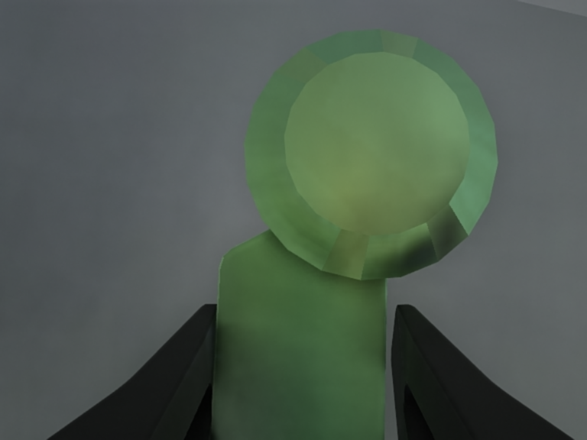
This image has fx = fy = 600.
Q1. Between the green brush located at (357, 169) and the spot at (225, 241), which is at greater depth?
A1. I'd go with the spot at (225, 241).

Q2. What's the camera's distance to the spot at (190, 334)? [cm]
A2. It's 9.7 centimeters away.

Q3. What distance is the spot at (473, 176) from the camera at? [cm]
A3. Maybe 9.2 centimeters.

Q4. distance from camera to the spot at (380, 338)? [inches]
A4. Approximately 4.1 inches.

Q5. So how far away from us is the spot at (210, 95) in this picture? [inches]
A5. 7.0 inches.

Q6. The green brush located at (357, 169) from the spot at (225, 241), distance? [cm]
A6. 8.7 centimeters

